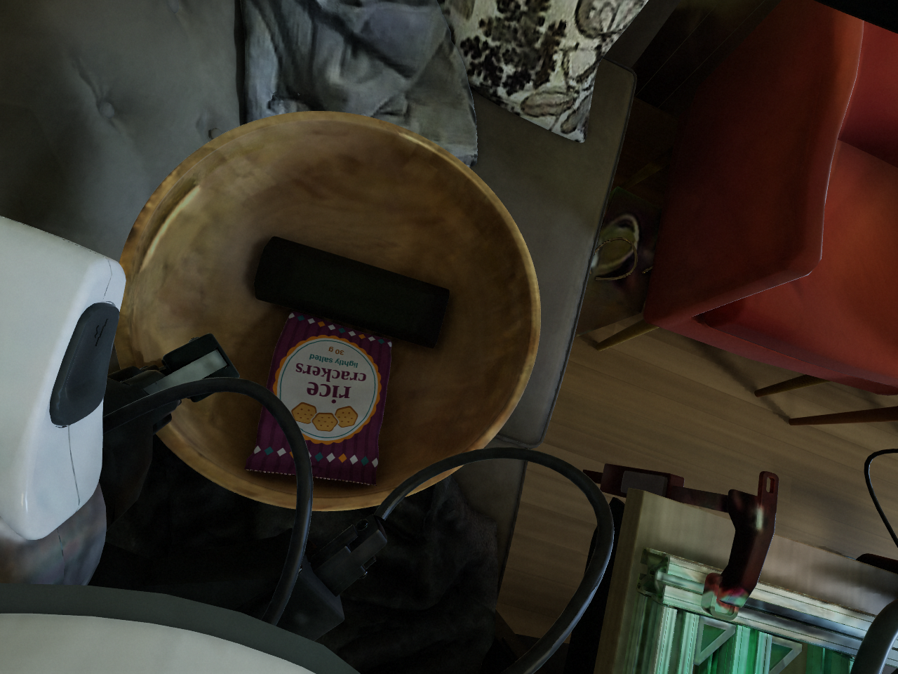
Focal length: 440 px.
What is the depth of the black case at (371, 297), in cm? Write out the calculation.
Physical size ≈ 16.0 cm
Opposite edges: (258, 265), (443, 318)
Apparent size = √((443 - 258)² + (318 - 265)²) = 192 px
Depth = focal length × physical size / apparent size = 440 × 16.0 / 192 = 36.7 cm
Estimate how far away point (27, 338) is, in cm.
9.7
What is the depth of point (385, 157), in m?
0.354
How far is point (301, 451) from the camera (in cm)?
14.3
